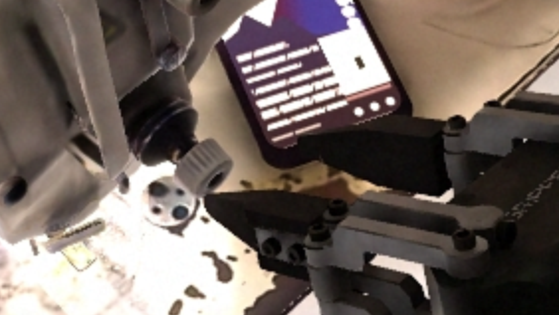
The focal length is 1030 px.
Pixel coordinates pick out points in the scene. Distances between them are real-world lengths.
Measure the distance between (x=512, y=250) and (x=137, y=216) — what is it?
27.4cm

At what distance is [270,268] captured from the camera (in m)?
0.295

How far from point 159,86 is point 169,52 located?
3.1 cm

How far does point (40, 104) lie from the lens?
0.301 m

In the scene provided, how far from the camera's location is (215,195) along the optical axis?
318 millimetres

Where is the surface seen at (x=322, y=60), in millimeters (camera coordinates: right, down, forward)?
(21, -48, 510)

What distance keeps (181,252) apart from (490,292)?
0.871ft

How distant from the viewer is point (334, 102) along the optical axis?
1.638 feet

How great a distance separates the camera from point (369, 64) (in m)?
0.510

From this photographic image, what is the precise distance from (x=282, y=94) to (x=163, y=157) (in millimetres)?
156

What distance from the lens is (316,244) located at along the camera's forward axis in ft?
0.847

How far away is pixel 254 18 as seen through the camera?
0.521 metres

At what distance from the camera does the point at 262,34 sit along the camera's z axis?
1.696ft

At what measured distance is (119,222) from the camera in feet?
1.572

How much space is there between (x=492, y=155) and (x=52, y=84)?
0.433 ft

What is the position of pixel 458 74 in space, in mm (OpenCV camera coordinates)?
(91, -42, 519)

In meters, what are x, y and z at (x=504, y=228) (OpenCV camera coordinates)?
(0.051, 0.016, 0.232)
